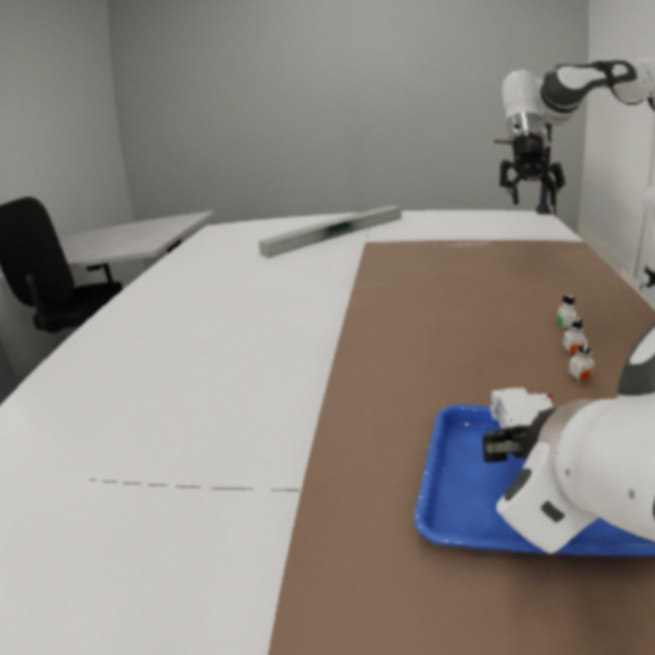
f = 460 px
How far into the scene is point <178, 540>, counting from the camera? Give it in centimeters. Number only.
54.8
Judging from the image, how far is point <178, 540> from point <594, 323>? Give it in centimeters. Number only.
93.7
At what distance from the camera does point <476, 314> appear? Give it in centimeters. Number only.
101.5
